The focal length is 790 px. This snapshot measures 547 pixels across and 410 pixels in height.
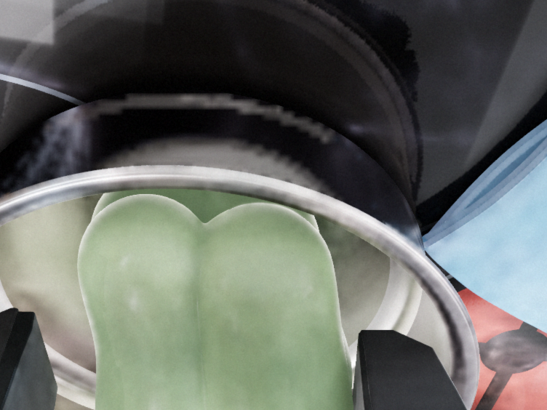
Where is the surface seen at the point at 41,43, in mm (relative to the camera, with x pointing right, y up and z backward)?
(-36, 25, -124)

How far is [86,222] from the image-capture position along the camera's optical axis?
0.477ft

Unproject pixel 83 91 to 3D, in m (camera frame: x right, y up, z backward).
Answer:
(-0.031, 0.019, -0.130)

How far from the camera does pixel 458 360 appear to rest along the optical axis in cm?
12.8

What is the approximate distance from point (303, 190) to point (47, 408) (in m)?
0.065

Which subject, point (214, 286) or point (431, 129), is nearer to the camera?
point (214, 286)

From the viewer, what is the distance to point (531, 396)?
0.185 m

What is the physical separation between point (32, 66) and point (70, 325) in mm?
60

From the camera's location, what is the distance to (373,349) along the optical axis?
0.125 metres

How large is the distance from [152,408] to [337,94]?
0.191ft

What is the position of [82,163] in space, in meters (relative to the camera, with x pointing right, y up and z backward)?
(-0.027, 0.006, -0.112)

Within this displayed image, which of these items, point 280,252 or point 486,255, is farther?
point 486,255

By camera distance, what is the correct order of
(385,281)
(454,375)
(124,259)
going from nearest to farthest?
(124,259) < (454,375) < (385,281)

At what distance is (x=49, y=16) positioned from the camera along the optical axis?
4.76 inches

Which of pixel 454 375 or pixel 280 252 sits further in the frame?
pixel 454 375

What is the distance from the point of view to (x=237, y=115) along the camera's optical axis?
0.121 meters

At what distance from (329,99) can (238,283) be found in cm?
3.9

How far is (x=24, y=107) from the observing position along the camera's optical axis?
0.131m

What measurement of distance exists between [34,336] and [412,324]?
0.073 m

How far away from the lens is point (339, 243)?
0.150 m

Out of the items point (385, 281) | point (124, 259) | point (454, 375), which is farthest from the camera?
point (385, 281)

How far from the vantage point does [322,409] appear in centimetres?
12.1

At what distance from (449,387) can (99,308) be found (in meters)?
0.053
